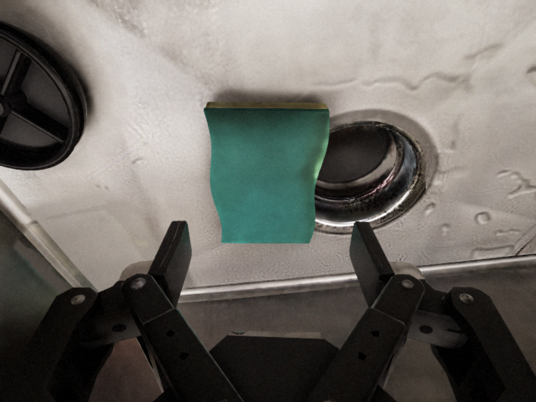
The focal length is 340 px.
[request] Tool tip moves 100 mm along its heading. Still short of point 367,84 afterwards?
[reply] no
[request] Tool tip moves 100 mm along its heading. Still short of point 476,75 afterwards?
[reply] no
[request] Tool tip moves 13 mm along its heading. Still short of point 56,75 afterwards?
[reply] yes
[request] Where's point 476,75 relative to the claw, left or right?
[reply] Right.
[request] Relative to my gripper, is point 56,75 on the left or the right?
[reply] Left!
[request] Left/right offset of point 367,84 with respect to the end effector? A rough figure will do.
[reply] From here, 6 cm to the right.
